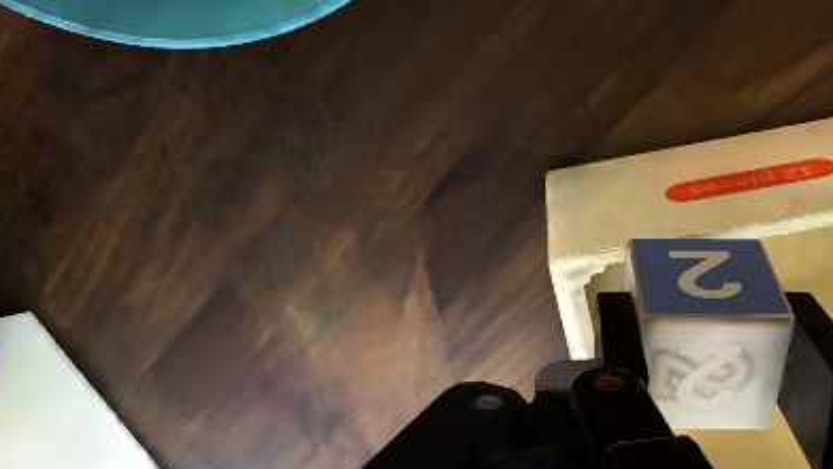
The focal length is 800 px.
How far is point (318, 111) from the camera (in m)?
0.288
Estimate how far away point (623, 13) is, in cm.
26.8
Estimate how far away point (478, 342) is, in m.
0.352
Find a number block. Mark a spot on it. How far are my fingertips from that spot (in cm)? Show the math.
Where the fingertips would meet: pixel (697, 334), depth: about 17.1 cm
Number block: pixel (699, 333), depth: about 15.3 cm
Ahead = object depth - fingertip depth = 15.3 - 17.1 = -1.8 cm
Right of the fingertips: about -0.3 cm
Down from the fingertips: about -0.1 cm
Straight-line distance = sqrt(ahead^2 + right^2 + down^2) = sqrt((-1.8)^2 + (-0.3)^2 + (-0.1)^2) = 1.8 cm
